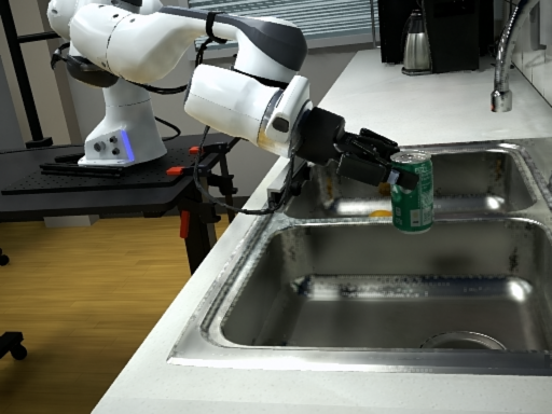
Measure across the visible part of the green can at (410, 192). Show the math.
True size ≈ 5.6 cm
Opposite edges: (391, 193), (433, 191)
Apparent size = sqrt((433 - 391)^2 + (193 - 191)^2) = 42 px
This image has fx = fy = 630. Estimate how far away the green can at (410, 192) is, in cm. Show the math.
Depth = focal length * true size / apparent size = 630 * 5.6 / 42 = 84.0 cm
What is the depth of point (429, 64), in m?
2.211
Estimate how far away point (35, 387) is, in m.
2.186
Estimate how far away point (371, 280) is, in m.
1.028
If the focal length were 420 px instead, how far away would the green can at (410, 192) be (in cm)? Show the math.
Depth = focal length * true size / apparent size = 420 * 5.6 / 42 = 56.0 cm
